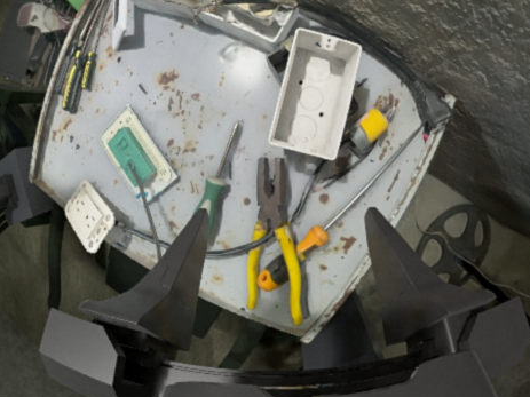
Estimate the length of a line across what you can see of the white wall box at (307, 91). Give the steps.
True size: about 6.0 cm
Edges: (281, 85), (350, 102)
Size in pixels = sqrt((350 - 281)^2 + (102 - 85)^2) = 71 px
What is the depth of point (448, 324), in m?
0.065
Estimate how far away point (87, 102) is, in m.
0.303
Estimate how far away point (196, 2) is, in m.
0.225
